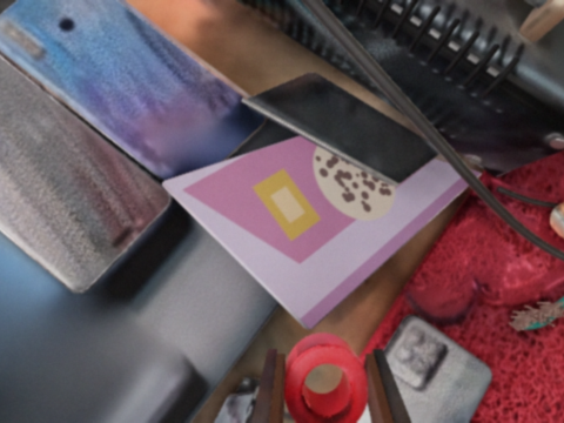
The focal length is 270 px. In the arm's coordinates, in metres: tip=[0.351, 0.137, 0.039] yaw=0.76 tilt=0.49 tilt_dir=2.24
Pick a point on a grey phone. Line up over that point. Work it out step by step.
Grey phone: pixel (39, 141)
Spot straight below the gripper: (308, 312)
Error right in the image ~ -0.175 m
Error up in the image ~ 0.114 m
Image right, in the arm's axes = (cos(yaw), sin(yaw)) = (cos(0.76), sin(0.76)) = (0.725, 0.689)
Image up, in the arm's axes = (-sin(yaw), cos(yaw)) = (-0.689, 0.725)
Move = error right * image right + error up * image up = -0.175 * (0.725, 0.689) + 0.114 * (-0.689, 0.725) = (-0.205, -0.038) m
Target = tip + move = (0.351, 0.137) + (-0.205, -0.038) = (0.146, 0.099) m
Distance to move = sqrt((-0.205)**2 + (-0.038)**2) = 0.208 m
Already lined up (within 0.02 m)? 0.208 >= 0.02, so no
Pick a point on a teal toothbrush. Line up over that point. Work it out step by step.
Teal toothbrush: pixel (534, 316)
Spot straight below the gripper: (308, 312)
Error right in the image ~ 0.156 m
Error up in the image ~ -0.001 m
Image right, in the arm's axes = (cos(yaw), sin(yaw)) = (cos(0.76), sin(0.76)) = (0.725, 0.689)
Image up, in the arm's axes = (-sin(yaw), cos(yaw)) = (-0.689, 0.725)
Move = error right * image right + error up * image up = 0.156 * (0.725, 0.689) + (-0.001) * (-0.689, 0.725) = (0.114, 0.107) m
Target = tip + move = (0.351, 0.137) + (0.114, 0.107) = (0.465, 0.244) m
Distance to move = sqrt(0.114**2 + 0.107**2) = 0.156 m
Already lined up (within 0.02 m)? 0.156 >= 0.02, so no
